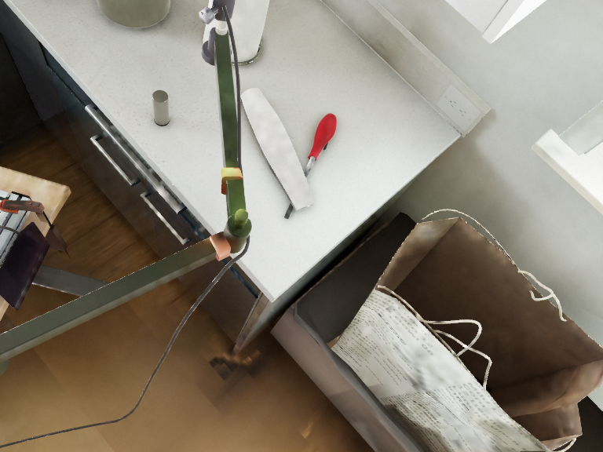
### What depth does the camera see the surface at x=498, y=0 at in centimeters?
58.7 cm

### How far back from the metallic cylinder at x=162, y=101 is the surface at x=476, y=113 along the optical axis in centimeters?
17.0 cm

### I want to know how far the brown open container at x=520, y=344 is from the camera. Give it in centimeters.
114.6 cm

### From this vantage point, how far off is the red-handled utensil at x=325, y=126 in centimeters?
110.1 cm

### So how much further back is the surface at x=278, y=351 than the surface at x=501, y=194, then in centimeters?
55.2 cm

